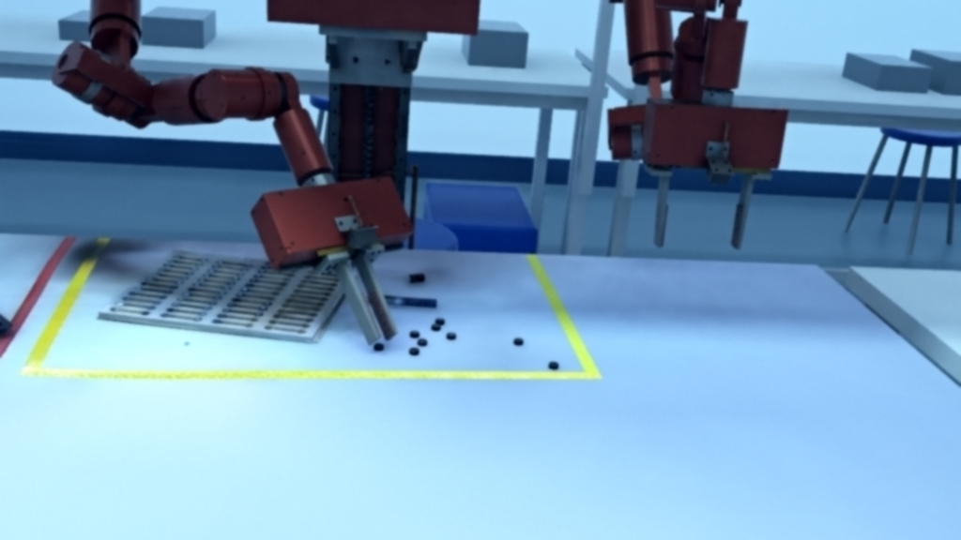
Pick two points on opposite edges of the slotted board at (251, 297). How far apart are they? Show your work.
True size ≈ 24.6 cm
Edge pixels: (132, 284), (339, 307)
Size in the image = √((339 - 132)² + (307 - 284)²) = 208 px
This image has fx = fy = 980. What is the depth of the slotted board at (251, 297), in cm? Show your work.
Distance = focal length · true size / size in the image = 980 · 24.6 / 208 = 115.9 cm
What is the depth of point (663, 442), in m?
0.920
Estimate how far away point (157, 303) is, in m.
1.110
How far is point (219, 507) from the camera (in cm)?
77.2
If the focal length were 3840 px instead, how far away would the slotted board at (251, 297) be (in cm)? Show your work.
Distance = focal length · true size / size in the image = 3840 · 24.6 / 208 = 454.2 cm
